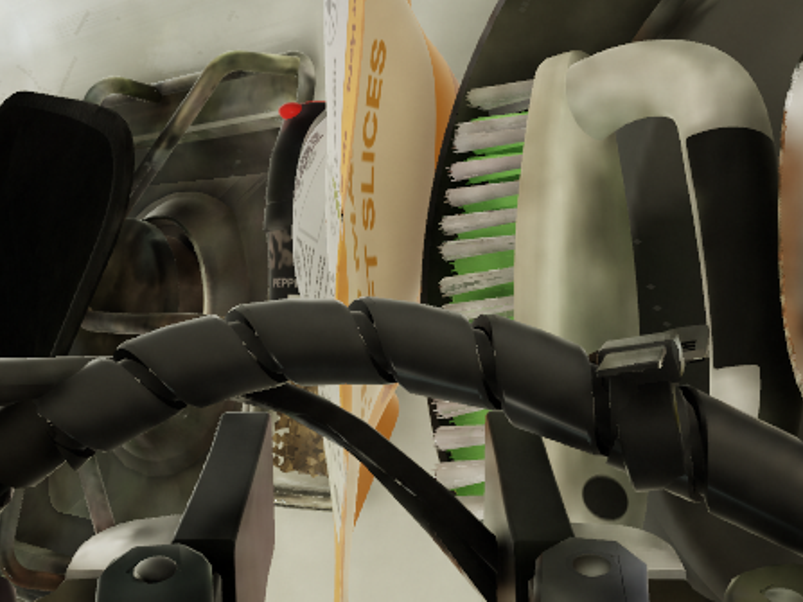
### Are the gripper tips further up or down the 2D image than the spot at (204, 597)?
Up

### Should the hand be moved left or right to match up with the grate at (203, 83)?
left

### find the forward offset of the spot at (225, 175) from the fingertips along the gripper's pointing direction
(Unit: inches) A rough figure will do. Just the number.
14

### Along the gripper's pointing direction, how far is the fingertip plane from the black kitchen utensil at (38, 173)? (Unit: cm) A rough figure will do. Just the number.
33

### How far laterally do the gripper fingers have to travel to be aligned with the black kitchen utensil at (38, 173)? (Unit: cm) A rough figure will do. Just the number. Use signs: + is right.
-15

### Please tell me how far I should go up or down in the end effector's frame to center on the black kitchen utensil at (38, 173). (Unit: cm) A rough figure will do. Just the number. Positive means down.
4

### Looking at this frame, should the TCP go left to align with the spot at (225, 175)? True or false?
True

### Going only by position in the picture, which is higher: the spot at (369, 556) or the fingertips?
The fingertips

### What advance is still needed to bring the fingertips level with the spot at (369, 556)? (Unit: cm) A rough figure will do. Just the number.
17

